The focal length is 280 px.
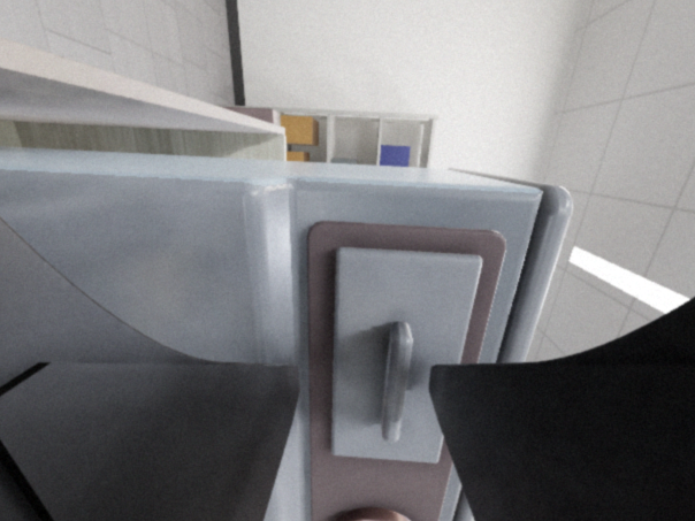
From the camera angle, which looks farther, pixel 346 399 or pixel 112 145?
pixel 112 145

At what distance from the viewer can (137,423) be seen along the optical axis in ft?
0.105

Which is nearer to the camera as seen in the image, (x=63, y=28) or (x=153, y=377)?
(x=153, y=377)

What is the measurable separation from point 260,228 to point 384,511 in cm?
15.8

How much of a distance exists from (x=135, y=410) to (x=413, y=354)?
9.2 cm

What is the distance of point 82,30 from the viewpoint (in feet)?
4.182

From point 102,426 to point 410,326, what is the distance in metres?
0.089

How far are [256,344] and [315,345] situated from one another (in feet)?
0.083

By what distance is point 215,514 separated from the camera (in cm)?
4.9

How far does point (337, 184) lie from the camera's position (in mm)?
95

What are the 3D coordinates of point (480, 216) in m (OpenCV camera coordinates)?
(0.045, -0.015, 0.095)

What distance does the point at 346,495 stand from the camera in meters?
0.146

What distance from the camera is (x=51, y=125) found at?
1.461 ft

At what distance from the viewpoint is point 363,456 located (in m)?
0.129

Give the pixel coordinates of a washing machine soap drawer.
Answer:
(413,299)

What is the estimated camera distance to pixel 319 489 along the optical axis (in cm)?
14.6

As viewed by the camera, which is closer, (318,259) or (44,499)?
(44,499)

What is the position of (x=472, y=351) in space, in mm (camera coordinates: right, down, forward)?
(49, 36, 110)
